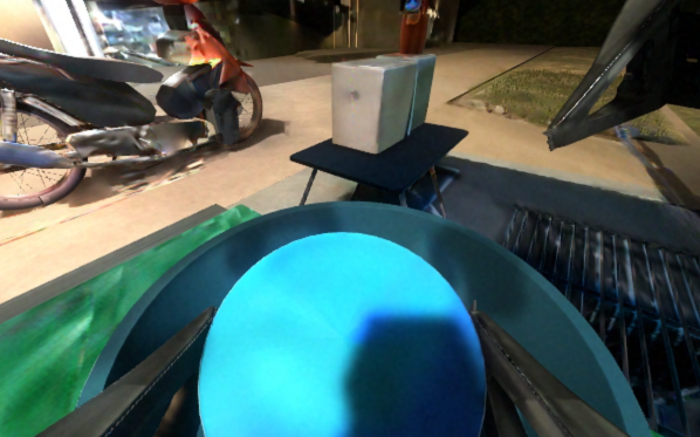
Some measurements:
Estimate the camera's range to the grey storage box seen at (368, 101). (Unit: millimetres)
924 millimeters
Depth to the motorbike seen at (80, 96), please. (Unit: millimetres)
1365 millimeters
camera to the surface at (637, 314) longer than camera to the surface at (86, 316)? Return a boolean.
true
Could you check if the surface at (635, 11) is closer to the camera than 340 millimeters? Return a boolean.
true
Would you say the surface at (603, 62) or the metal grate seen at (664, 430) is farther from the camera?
the metal grate seen at (664, 430)
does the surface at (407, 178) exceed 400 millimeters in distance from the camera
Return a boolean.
true
